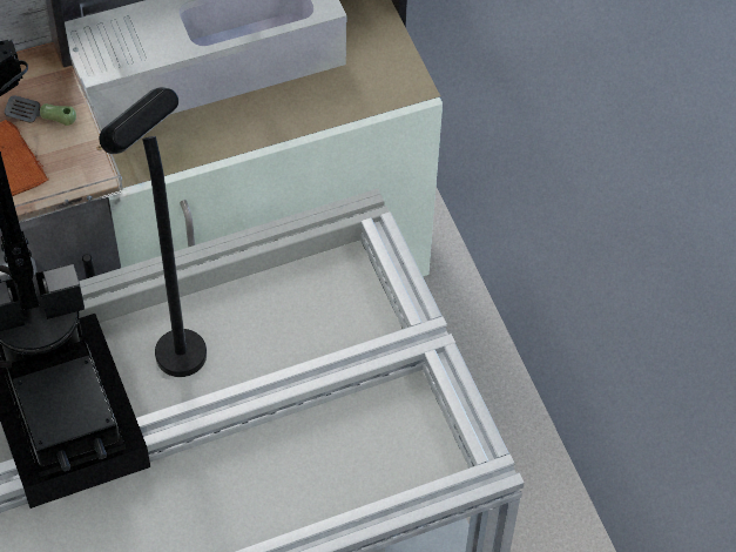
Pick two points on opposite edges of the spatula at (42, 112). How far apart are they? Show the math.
Actual size ≈ 8.9 cm
Edges: (6, 105), (74, 119)
Size in the image = √((74 − 6)² + (119 − 105)²) = 69 px
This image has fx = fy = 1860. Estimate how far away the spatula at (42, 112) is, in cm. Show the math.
Distance from the camera = focal length × actual size ÷ size in the image = 1860 × 8.9 ÷ 69 = 239.9 cm
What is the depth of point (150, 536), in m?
2.05
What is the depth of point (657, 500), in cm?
263.1
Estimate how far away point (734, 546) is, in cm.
260.0
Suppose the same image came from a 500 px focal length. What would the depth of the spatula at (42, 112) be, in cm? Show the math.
Distance from the camera = focal length × actual size ÷ size in the image = 500 × 8.9 ÷ 69 = 64.5 cm
